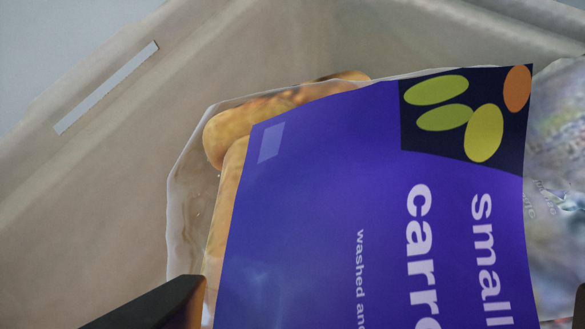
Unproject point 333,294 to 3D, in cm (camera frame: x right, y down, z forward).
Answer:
(0.5, 1.7, 9.1)

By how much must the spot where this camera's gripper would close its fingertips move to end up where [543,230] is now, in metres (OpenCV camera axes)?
(0.036, -0.010, 0.028)

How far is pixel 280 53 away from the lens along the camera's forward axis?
194 millimetres

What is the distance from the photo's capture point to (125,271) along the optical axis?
0.165 m

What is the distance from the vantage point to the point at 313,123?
0.119 m

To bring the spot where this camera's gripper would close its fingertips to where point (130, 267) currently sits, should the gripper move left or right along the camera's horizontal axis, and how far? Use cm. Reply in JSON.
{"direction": "left", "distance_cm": 5.4}

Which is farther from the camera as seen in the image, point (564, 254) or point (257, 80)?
point (257, 80)

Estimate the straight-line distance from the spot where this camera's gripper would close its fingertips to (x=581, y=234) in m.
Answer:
0.051

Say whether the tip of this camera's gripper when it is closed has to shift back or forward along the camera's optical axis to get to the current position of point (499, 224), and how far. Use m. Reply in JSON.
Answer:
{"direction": "back", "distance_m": 0.020}

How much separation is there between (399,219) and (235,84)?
99 mm

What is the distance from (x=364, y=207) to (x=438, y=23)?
0.311 ft

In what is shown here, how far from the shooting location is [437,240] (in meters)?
0.090

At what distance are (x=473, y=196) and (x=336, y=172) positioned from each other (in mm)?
22

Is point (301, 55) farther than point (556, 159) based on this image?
Yes

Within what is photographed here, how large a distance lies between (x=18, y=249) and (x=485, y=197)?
99 millimetres

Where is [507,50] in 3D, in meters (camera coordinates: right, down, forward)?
(0.054, -0.028, 0.170)

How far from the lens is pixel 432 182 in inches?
3.85

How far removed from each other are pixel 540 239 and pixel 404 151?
5.0cm

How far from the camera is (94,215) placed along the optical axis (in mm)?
157

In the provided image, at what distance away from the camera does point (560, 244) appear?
0.137 m

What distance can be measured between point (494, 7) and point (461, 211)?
9.5 cm

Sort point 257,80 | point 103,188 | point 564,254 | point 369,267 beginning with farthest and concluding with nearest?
point 257,80 → point 103,188 → point 564,254 → point 369,267

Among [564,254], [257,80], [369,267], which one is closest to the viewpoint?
[369,267]

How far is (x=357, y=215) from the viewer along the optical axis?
97mm

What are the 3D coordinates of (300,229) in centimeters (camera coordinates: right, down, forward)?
(0.1, 1.0, 10.2)

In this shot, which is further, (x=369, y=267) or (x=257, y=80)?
(x=257, y=80)

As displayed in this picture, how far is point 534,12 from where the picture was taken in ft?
0.546
